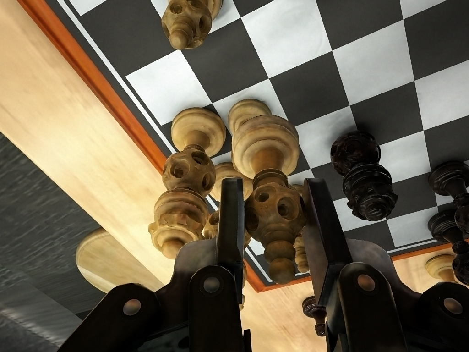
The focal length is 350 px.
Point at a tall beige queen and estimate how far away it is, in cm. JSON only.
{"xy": [179, 201], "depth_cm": 16.9}
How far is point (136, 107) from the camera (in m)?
0.233
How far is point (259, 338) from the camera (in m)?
0.485
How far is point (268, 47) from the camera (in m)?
0.205
